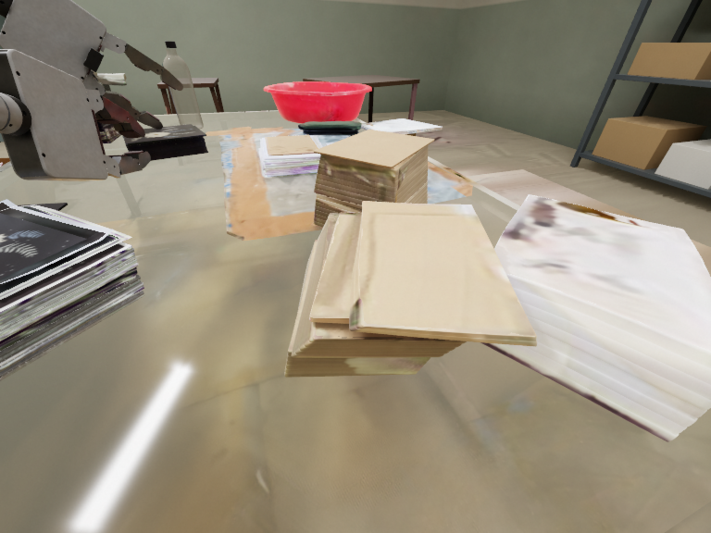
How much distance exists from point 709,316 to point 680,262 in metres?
0.077

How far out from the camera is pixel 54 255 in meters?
0.308

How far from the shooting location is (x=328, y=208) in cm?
46.6

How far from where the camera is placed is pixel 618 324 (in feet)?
0.729

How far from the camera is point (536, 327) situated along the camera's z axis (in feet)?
0.860

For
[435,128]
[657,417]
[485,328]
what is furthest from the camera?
[435,128]

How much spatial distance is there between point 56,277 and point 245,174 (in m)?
0.459

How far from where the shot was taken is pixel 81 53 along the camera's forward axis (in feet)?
2.147

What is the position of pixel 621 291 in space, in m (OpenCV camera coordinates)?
(0.213, 0.020, 0.242)

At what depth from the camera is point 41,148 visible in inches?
15.67

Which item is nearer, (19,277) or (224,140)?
(19,277)

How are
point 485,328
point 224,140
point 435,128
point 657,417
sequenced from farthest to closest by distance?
point 435,128
point 224,140
point 657,417
point 485,328

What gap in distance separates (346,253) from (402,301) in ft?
0.294

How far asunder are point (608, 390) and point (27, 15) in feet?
3.565

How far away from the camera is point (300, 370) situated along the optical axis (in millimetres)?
262

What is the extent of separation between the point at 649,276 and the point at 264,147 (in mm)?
743

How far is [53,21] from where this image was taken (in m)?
0.611

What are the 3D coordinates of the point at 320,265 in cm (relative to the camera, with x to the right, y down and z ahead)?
(-3.4, -0.1, 29.3)

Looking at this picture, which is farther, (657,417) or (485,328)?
(657,417)

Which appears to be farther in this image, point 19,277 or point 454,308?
point 19,277

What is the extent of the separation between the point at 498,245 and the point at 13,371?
462 millimetres

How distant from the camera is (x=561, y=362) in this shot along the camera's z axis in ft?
0.855

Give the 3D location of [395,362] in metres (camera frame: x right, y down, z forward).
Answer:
(0.034, 0.080, 0.254)
